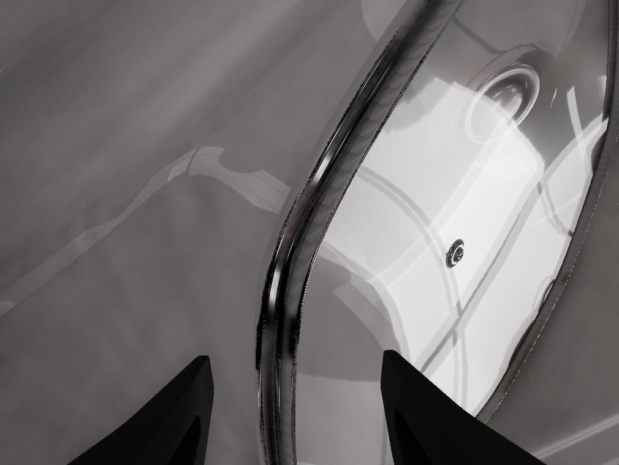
Can you tell how far the spot at (316, 221) is from the camera? -> 9.1 centimeters
Can you tell how far the spot at (211, 175) is from the camera? -> 17.0 centimeters
Can you tell how far the spot at (91, 107) is from the camera? -> 6.1 centimeters
Can you tell how far the spot at (108, 188) is from the camera? -> 11.9 centimeters
Can you tell how far the spot at (204, 164) is from the camera? -> 16.6 centimeters
Can you tell how far the spot at (398, 46) is from the camera? -> 9.4 centimeters
